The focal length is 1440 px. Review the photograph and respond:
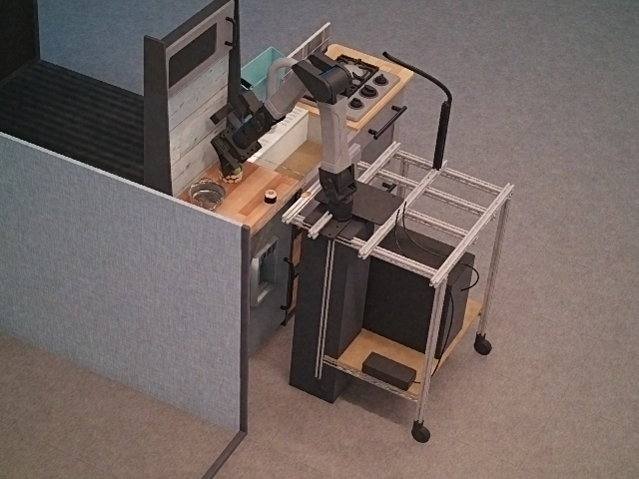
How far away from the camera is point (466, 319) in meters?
4.058

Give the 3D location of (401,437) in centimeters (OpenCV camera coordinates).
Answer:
(22.4, 53.9, 391.6)

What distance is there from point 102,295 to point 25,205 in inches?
12.27

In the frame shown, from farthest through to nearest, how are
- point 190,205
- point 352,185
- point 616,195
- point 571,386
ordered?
point 616,195 → point 571,386 → point 352,185 → point 190,205

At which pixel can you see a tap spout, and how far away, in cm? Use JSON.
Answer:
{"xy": [271, 68], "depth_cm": 396.8}

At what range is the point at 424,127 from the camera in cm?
512.1

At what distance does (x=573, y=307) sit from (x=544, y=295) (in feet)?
0.318

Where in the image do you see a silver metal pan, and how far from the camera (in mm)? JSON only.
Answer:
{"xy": [204, 197], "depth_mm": 3827}

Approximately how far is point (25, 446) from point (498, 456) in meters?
1.261

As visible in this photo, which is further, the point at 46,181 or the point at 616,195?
the point at 616,195

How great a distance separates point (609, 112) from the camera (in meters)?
5.291

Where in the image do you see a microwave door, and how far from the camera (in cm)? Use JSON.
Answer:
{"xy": [179, 70], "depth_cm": 356.1}

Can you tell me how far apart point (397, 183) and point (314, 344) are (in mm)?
493

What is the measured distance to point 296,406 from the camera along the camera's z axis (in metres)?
3.979

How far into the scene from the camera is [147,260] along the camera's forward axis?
3623 millimetres

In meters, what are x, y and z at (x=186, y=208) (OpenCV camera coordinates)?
(-0.318, -0.075, 3.434)

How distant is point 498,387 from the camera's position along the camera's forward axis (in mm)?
4097

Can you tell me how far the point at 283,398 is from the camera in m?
3.999

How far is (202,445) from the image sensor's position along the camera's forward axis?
3839 millimetres

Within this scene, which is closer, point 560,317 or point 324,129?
point 324,129
